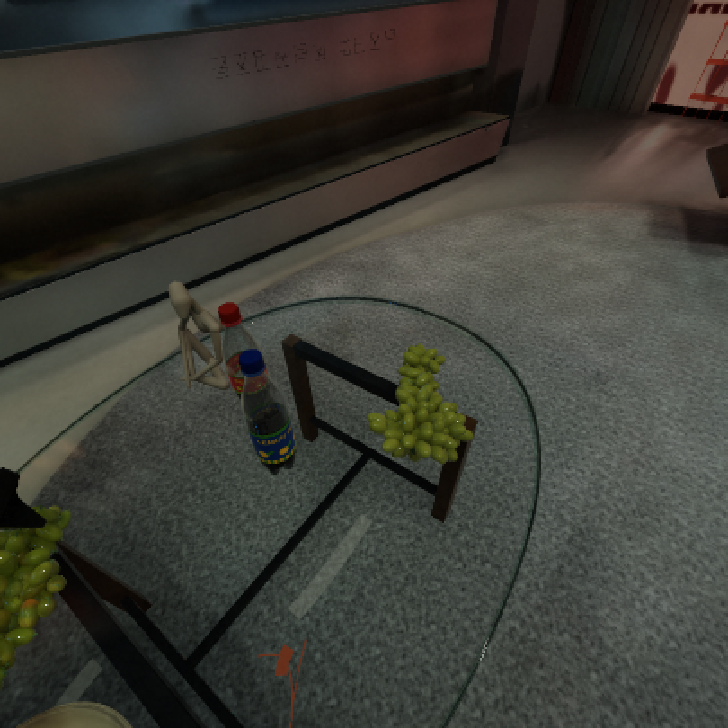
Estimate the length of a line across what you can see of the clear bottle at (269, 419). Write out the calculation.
Real span ≈ 6.2 cm
Opposite edges: (246, 427), (289, 413)
Span in the image = √((289 − 246)² + (427 − 413)²) = 45 px
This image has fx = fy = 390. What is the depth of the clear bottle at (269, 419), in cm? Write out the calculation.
Distance from the camera = focal length × real span / span in the image = 390 × 6.2 / 45 = 53.7 cm
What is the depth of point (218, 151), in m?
1.80
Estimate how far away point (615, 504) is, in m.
0.97
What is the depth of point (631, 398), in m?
1.20
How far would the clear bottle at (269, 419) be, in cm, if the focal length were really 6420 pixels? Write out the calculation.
Distance from the camera = focal length × real span / span in the image = 6420 × 6.2 / 45 = 884.5 cm
